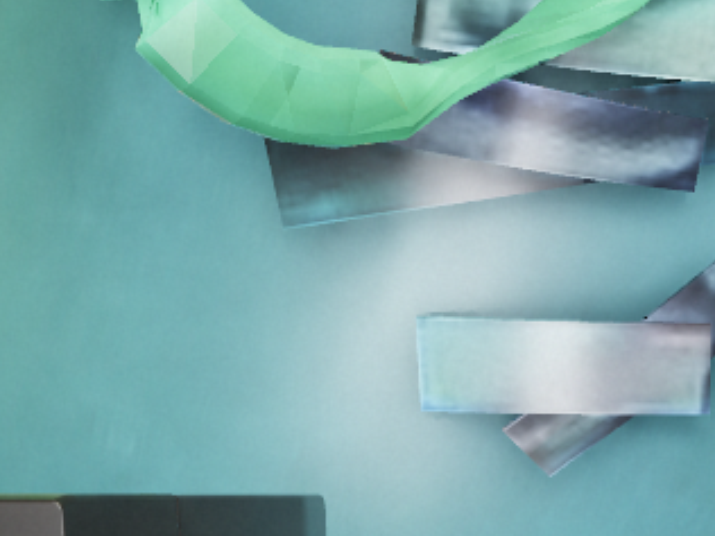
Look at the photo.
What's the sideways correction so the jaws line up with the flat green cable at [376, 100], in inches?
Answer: To line the gripper up with the flat green cable at [376, 100], it needs to move 1.1 in left.
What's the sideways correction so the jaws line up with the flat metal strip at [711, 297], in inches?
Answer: To line the gripper up with the flat metal strip at [711, 297], it needs to move 1.2 in right.
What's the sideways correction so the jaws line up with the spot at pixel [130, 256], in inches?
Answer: To line the gripper up with the spot at pixel [130, 256], it needs to move 3.2 in left.
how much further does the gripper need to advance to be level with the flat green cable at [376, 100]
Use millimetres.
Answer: The forward distance from the fingertips along the gripper's axis to the flat green cable at [376, 100] is 18 mm.
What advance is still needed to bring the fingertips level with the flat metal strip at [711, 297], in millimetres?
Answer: Depth-wise, along the approach, the flat metal strip at [711, 297] lies in front of the fingers by 65 mm.
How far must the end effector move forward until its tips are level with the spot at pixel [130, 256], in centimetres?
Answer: Measured along the approach axis, the fingertips are short of the spot at pixel [130, 256] by 6.6 cm.
